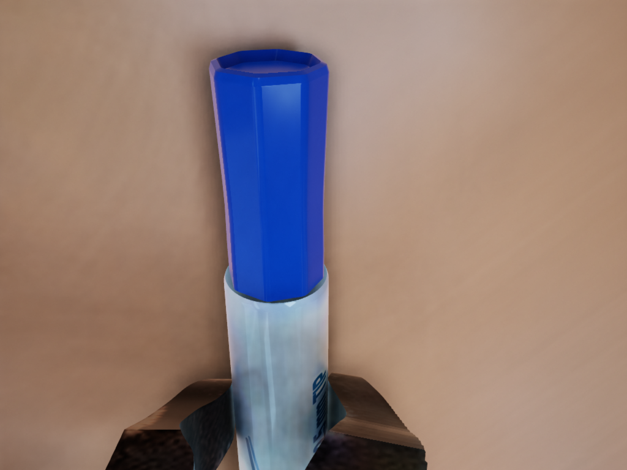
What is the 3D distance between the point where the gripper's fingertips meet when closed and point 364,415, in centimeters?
2.5

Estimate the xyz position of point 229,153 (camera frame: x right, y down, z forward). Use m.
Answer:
(-0.011, -0.011, 0.074)

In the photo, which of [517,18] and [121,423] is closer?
[517,18]

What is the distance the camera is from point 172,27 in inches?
3.05

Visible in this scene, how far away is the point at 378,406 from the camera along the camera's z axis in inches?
3.61

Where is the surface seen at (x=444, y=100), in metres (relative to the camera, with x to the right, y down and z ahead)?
(0.022, -0.023, 0.093)

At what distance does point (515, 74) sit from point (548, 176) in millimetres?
23

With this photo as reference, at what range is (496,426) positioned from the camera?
141 millimetres

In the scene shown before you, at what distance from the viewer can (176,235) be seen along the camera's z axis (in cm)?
9.3

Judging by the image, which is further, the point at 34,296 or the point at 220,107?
the point at 34,296

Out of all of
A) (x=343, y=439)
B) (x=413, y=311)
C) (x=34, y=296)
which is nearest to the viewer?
(x=343, y=439)

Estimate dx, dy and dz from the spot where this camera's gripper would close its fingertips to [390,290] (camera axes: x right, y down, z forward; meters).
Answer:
(0.015, -0.019, 0.001)

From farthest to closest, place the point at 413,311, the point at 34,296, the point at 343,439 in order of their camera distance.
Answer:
the point at 413,311, the point at 34,296, the point at 343,439

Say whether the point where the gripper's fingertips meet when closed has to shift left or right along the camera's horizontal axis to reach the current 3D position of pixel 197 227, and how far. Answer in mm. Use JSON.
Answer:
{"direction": "left", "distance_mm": 20}

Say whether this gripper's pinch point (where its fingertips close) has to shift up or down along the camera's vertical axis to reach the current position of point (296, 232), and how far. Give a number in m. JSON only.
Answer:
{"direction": "up", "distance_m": 0.030}

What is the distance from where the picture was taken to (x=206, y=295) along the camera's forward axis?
3.95 inches

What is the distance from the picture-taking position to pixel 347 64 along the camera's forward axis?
8.6 cm

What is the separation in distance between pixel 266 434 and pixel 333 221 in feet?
0.127

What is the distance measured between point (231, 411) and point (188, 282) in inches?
0.99

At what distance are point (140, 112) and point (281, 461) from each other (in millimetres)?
64

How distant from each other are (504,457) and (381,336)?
6.2 centimetres

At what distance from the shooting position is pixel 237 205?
0.256ft

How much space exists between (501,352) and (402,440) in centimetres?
6.4

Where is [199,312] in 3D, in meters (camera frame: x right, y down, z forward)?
(-0.021, 0.014, 0.102)

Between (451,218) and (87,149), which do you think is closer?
(87,149)

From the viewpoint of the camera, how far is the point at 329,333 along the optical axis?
0.112 meters

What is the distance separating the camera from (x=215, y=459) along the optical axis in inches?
3.88
